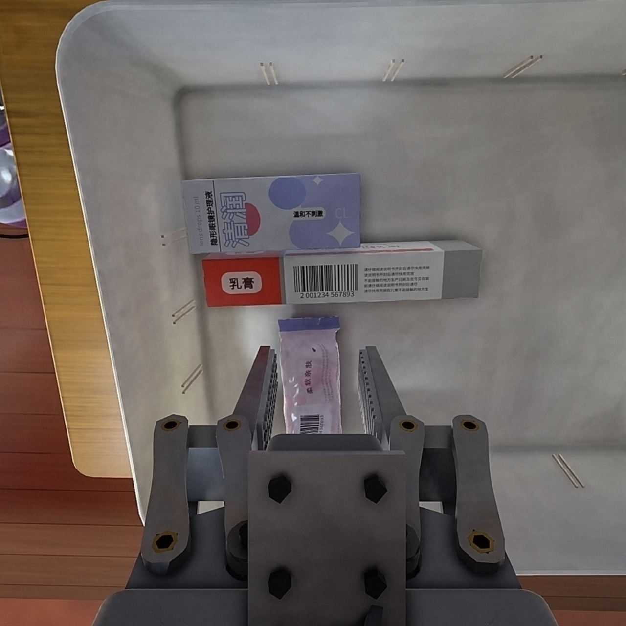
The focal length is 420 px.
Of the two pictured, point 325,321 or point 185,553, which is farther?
point 325,321

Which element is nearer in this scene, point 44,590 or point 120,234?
point 120,234

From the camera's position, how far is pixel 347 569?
0.072 m

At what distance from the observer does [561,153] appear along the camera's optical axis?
0.227m

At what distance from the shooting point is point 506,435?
11.10 inches

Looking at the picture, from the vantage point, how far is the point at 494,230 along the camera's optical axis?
0.240m

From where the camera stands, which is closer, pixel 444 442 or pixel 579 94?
pixel 444 442

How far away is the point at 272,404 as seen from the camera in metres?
0.178

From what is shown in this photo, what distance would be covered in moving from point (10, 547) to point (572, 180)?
4.927 ft

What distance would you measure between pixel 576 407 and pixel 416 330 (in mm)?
120

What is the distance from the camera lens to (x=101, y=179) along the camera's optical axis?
0.159 m

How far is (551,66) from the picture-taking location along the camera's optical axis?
0.651ft

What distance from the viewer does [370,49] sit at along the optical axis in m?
0.170

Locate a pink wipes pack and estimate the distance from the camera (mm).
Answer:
(321, 371), 234 mm

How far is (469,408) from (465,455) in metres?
0.161

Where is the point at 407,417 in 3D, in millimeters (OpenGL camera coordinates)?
(32, -35, -142)

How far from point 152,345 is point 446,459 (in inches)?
5.44

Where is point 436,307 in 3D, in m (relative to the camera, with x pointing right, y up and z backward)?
(0.074, 0.003, -0.255)
